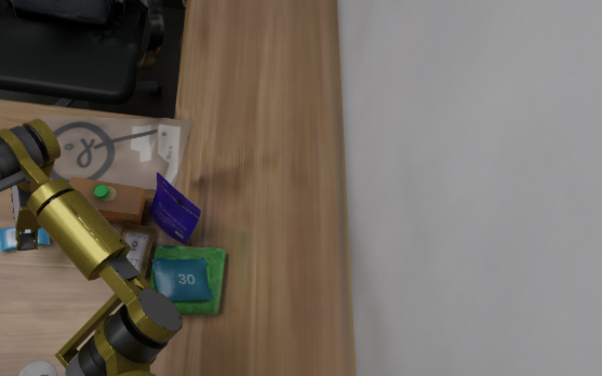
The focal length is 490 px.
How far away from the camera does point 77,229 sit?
2.023ft

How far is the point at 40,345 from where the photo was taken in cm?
94.8

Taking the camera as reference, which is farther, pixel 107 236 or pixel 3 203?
pixel 3 203

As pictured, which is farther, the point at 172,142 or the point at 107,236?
the point at 172,142

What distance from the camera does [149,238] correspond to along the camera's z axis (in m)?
1.052

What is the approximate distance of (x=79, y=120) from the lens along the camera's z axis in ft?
3.745

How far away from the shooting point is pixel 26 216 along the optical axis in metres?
0.804

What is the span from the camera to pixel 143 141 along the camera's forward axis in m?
1.159

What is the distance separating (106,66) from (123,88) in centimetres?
9.4

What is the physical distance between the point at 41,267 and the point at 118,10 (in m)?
0.943

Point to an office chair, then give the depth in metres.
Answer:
(88, 64), 1.560 metres

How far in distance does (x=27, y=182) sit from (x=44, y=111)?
556mm

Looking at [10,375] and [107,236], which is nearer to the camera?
[107,236]

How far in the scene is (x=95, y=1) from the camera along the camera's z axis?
1.518 meters

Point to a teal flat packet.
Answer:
(179, 274)

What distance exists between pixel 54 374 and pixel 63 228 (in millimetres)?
476

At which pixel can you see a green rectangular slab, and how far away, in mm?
(195, 305), 1026 mm

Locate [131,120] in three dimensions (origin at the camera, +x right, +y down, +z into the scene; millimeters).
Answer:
(-413, -163, 1175)

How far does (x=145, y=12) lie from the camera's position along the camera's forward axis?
5.602ft

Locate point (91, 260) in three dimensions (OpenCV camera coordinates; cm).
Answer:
(-26.6, 9.2, 61.0)
